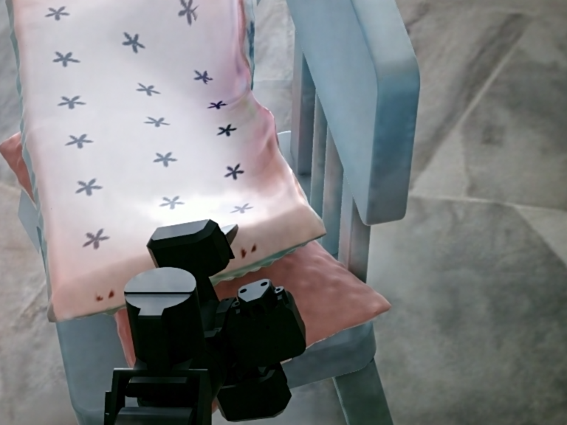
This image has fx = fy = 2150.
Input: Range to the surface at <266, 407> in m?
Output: approx. 1.82 m
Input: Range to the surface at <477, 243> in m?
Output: approx. 2.47 m
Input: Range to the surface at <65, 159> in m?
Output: approx. 1.98 m
